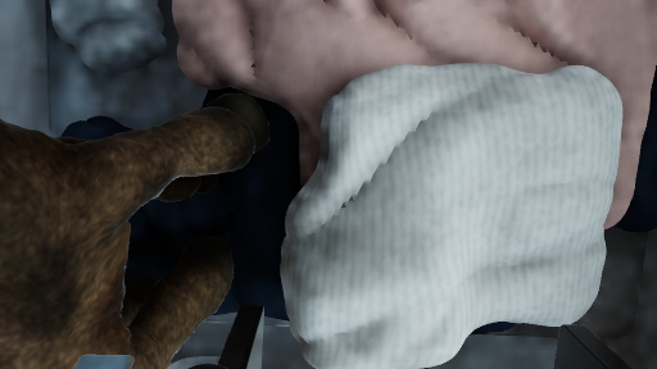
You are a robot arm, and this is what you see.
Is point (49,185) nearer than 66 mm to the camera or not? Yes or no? no
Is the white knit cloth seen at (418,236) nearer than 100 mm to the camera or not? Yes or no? no
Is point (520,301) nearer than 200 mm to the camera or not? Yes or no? no
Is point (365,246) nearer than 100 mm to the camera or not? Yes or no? no
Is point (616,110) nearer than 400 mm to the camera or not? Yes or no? yes
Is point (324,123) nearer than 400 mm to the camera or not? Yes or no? yes
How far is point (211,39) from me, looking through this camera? Somewhere near 236 mm.
